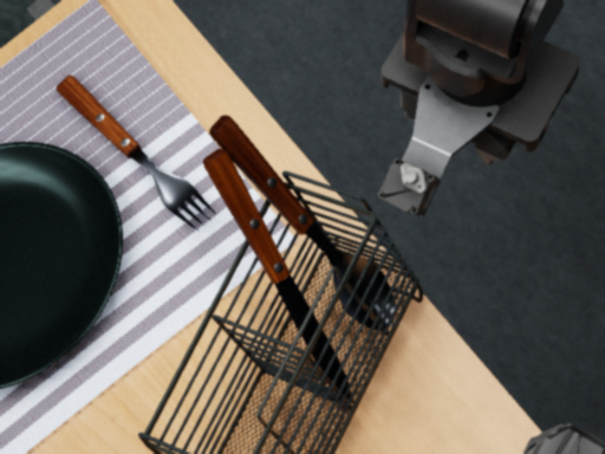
What distance is the fork located at (x=175, y=192) from the camera at? Approx. 1.55 m
What is the direct line distance between the black wire utensil basket located at (x=339, y=399) and the brown handled utensil located at (x=228, y=130)? Approx. 0.20 m
Which lies at a shorter distance from the camera: the brown handled utensil located at (x=228, y=130) or the surface at (x=598, y=383)? The brown handled utensil located at (x=228, y=130)
How far is it from the fork located at (x=175, y=192) over to the surface at (x=479, y=251)? Approx. 0.70 m
